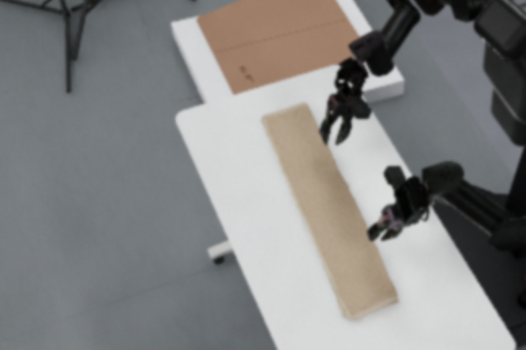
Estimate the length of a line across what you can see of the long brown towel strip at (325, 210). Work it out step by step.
Actual size: about 16.5 cm
Opposite edges: (304, 220), (354, 199)
Size in pixels = sqrt((354 - 304)^2 + (220 - 199)^2) = 54 px
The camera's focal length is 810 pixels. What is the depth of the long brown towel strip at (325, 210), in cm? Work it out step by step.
Depth = focal length * actual size / size in pixels = 810 * 16.5 / 54 = 247.5 cm
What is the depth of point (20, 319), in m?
3.088
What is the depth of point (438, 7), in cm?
242.9
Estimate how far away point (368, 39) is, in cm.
232.3
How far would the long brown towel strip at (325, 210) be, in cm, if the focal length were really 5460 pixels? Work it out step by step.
Depth = focal length * actual size / size in pixels = 5460 * 16.5 / 54 = 1668.3 cm
